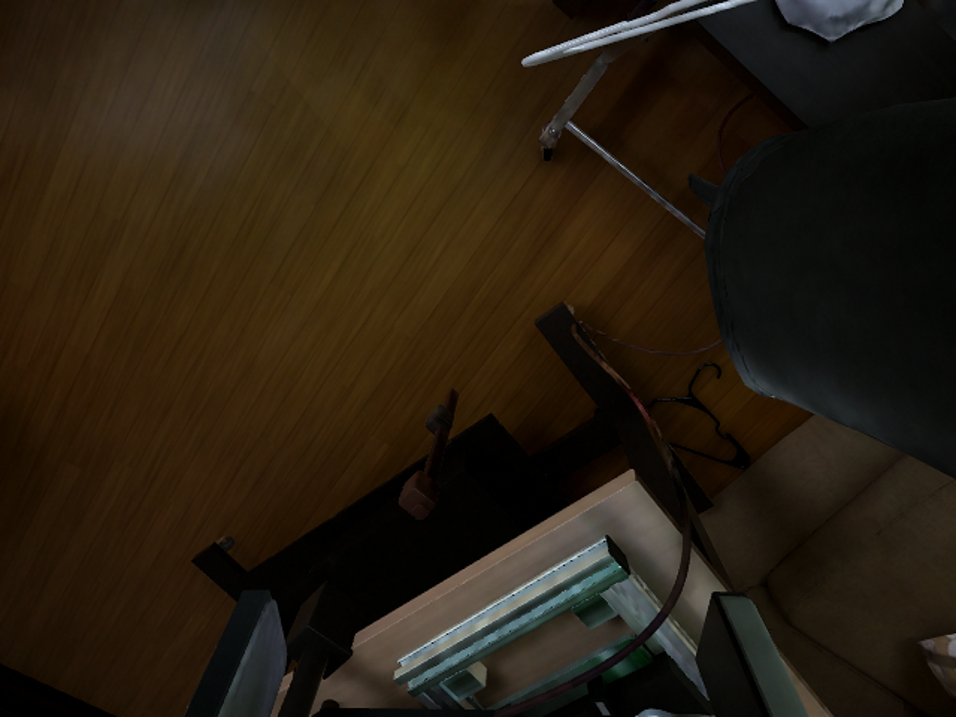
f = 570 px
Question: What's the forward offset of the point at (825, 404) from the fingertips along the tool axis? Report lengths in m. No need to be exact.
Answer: 0.14 m.

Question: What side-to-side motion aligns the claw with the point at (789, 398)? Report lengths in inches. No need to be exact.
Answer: 6 in to the right.

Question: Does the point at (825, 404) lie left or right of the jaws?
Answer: Right.

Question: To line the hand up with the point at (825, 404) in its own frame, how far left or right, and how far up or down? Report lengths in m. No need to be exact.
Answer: 0.16 m to the right and 0.04 m down.

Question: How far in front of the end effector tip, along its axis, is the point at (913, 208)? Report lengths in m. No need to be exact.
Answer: 0.12 m.

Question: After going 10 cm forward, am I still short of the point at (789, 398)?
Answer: Yes.

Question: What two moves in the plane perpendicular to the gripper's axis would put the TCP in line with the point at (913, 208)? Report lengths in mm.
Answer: 161 mm to the right and 53 mm up.

